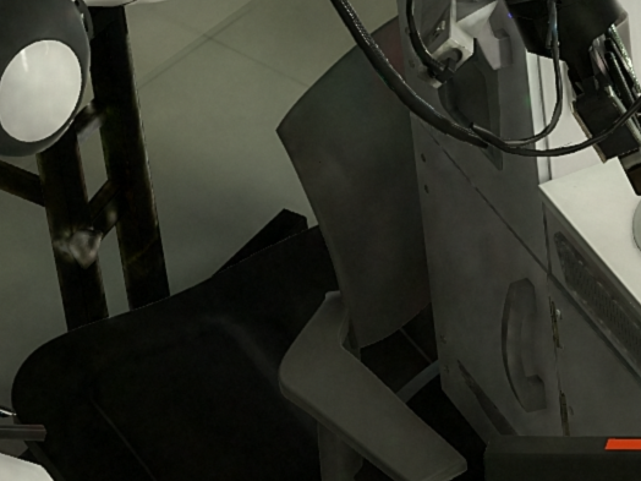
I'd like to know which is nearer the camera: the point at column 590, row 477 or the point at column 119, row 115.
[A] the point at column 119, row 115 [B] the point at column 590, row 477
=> B
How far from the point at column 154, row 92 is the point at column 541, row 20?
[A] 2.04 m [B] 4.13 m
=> A
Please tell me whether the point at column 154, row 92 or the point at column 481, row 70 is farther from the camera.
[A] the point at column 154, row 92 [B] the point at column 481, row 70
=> A
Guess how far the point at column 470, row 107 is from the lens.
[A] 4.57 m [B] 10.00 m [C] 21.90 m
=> A
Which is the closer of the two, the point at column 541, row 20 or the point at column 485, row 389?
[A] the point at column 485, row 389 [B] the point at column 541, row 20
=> B
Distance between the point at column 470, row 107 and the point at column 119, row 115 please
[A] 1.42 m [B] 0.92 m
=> B
